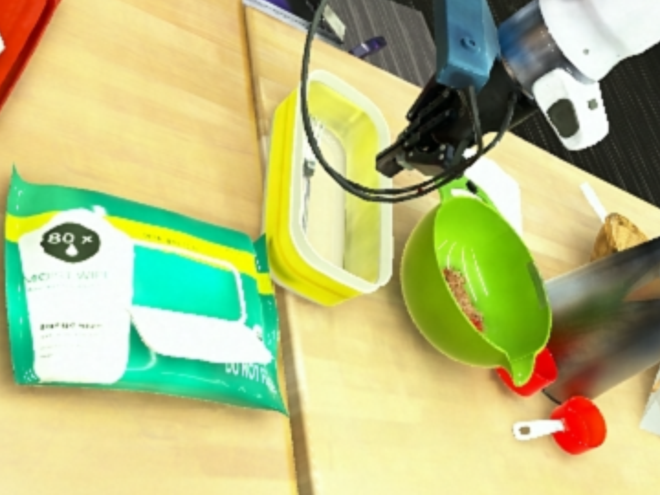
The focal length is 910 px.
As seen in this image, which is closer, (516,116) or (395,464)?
(516,116)

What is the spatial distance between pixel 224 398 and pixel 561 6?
0.407 m

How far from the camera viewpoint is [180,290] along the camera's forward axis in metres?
0.701

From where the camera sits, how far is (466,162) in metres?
0.741

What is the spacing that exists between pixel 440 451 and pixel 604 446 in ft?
1.031

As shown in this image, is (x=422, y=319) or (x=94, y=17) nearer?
(x=94, y=17)

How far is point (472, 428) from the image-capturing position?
0.945m

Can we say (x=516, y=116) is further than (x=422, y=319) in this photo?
No

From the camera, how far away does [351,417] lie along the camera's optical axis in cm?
83.4

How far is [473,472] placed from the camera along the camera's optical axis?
3.004 ft

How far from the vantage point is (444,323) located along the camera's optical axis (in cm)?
88.0

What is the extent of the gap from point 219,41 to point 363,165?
0.196 metres

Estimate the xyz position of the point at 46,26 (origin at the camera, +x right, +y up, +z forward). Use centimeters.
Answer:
(-23.4, 18.4, 78.1)

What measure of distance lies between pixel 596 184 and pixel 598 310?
0.504 meters

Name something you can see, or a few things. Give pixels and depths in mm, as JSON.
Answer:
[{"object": "green wipes package", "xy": [70, 327], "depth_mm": 638}, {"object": "smaller red measuring cup", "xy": [583, 426], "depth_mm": 1066}, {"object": "green bowl", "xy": [506, 264], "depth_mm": 1024}]

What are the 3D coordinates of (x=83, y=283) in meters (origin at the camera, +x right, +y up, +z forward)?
(-0.170, -0.024, 0.658)

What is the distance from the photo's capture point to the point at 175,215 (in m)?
0.735

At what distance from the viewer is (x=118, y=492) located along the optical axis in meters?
0.651
